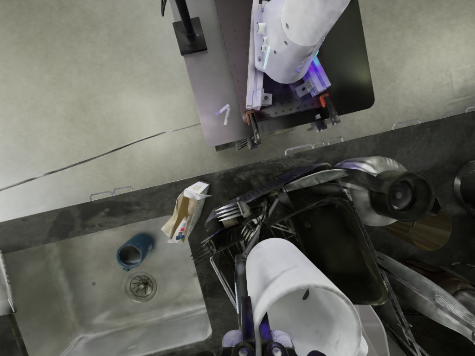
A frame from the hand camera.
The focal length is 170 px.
With 7 centimeters more along my pointing direction, would I still be short of the fork seen at [214, 244]?
Answer: yep
Check: the fork seen at [214, 244] lies to the left of the end effector?
Answer: yep
